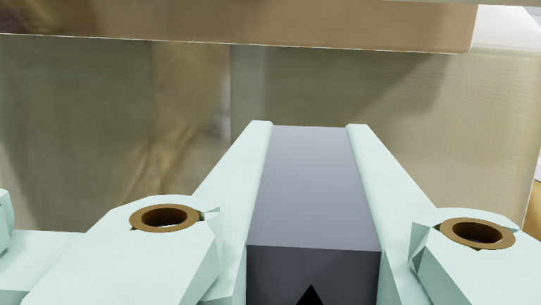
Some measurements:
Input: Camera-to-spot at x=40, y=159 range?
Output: Looks like 0.45 m.
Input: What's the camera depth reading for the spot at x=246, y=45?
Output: Close to 0.35 m.
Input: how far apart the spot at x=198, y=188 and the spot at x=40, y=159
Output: It comes to 0.43 m.
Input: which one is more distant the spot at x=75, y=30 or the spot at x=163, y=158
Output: The farther one is the spot at x=163, y=158.
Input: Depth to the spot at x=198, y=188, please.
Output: Approximately 0.07 m.
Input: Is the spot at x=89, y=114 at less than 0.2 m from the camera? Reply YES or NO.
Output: NO.
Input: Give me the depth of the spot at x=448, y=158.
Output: 0.34 m from the camera.
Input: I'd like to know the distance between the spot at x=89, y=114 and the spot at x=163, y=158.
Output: Around 0.07 m.
